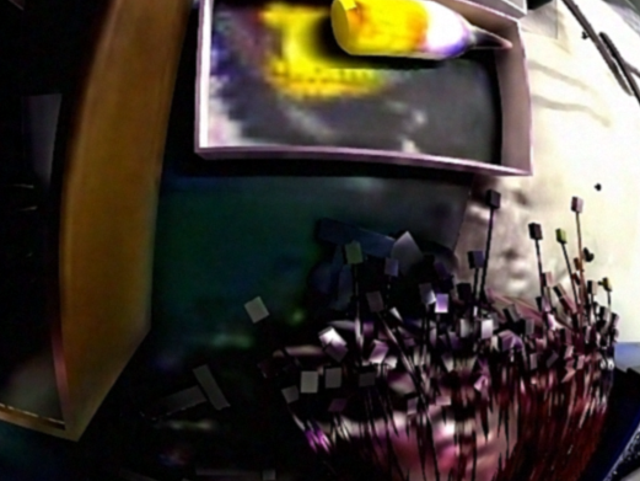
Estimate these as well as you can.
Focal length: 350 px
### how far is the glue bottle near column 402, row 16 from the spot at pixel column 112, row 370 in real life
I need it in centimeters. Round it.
~16 cm

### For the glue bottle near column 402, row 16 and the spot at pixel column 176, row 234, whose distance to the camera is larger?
the spot at pixel column 176, row 234

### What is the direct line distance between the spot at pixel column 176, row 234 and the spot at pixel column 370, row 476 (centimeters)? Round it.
~12 cm

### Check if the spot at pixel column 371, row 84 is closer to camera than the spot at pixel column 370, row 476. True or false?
false

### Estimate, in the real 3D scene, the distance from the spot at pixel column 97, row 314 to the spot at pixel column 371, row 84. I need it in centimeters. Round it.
~13 cm

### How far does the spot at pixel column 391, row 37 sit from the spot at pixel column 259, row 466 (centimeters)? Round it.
~20 cm

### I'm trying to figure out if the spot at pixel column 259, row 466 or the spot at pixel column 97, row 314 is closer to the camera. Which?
the spot at pixel column 97, row 314

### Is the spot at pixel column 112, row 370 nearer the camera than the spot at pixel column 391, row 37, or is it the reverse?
the spot at pixel column 112, row 370

